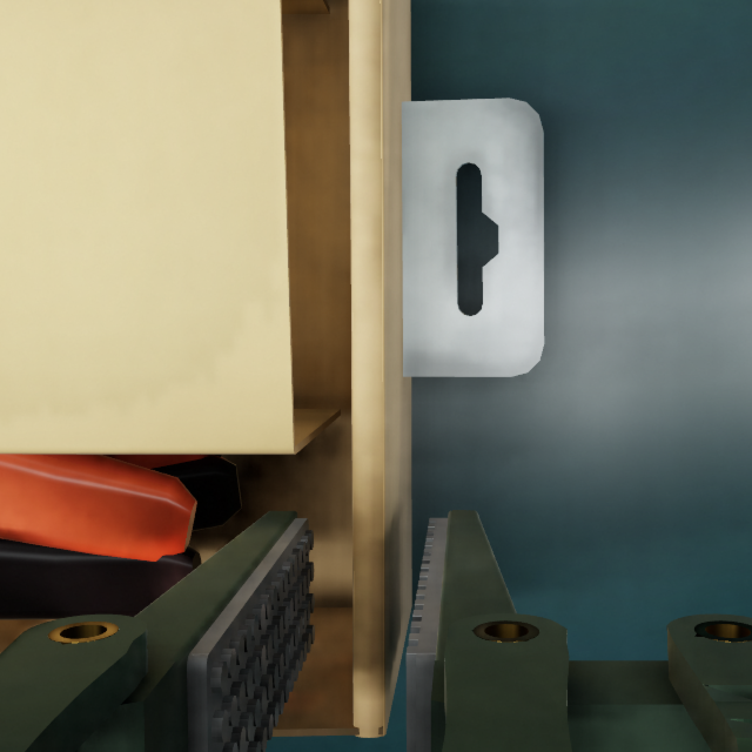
Relative to the jaws, the side-to-side position of pixel (321, 646) is 12 millimeters to the left.
In the wrist camera image, the vertical offset of pixel (321, 646) from the gripper's pointing line is 19 millimeters down.
